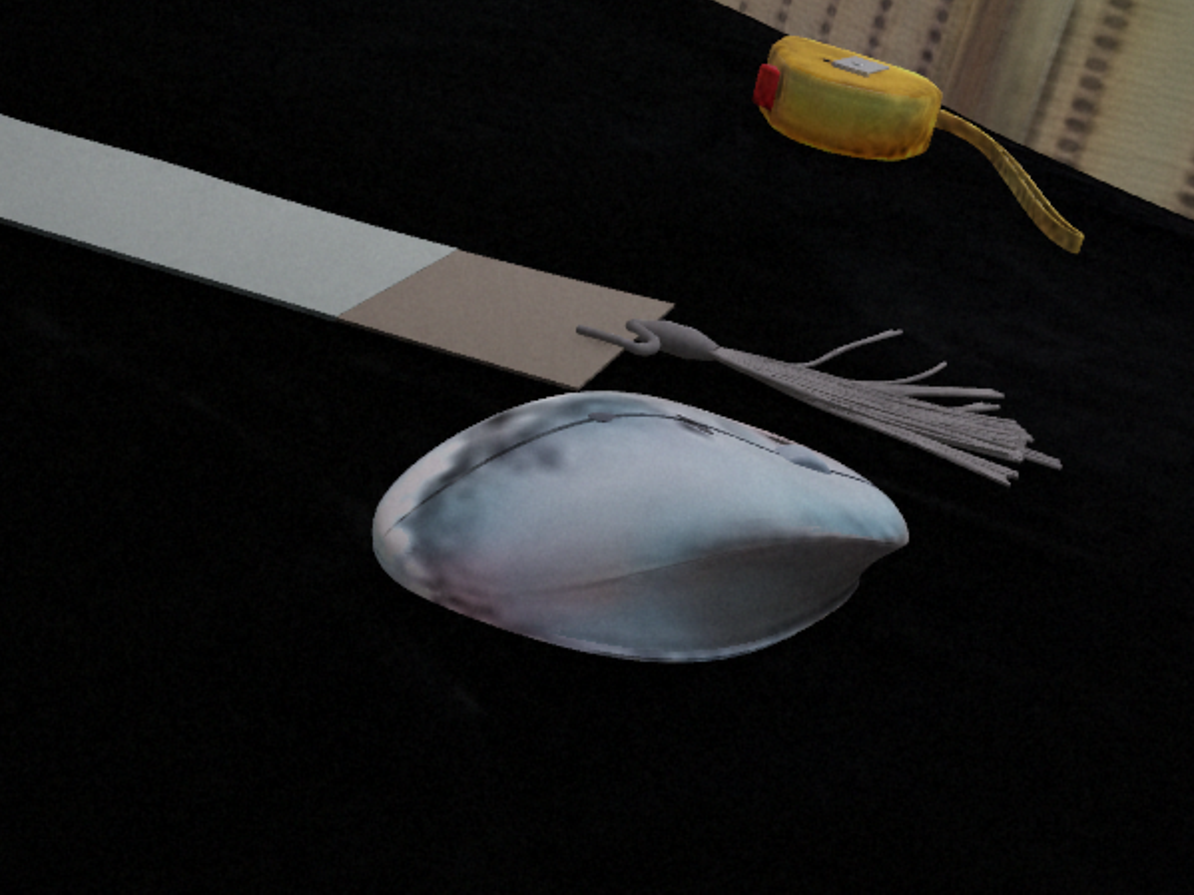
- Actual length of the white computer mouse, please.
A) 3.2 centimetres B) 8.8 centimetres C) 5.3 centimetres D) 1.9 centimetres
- B) 8.8 centimetres
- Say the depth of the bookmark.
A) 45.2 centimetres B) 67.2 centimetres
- A) 45.2 centimetres
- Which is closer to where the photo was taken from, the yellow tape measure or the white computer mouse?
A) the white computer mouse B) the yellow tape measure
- A) the white computer mouse
